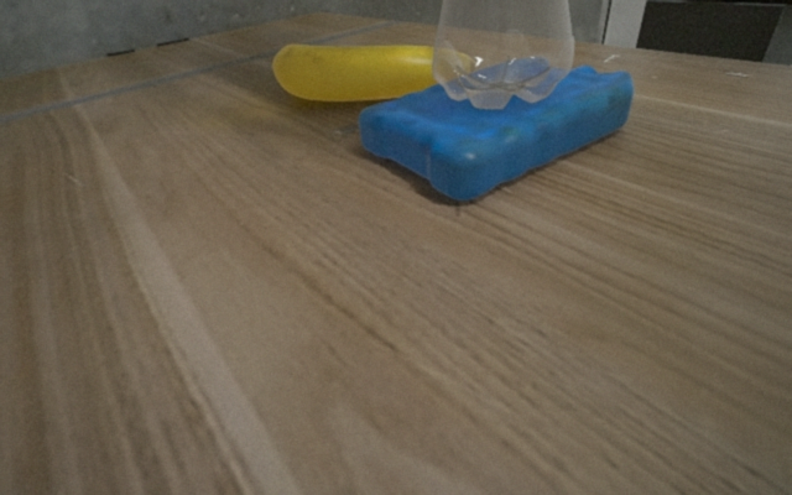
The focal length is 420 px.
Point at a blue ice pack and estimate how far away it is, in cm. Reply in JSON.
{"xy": [463, 136], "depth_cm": 18.5}
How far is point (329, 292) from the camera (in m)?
0.147
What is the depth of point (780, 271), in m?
0.134
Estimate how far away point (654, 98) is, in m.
0.261
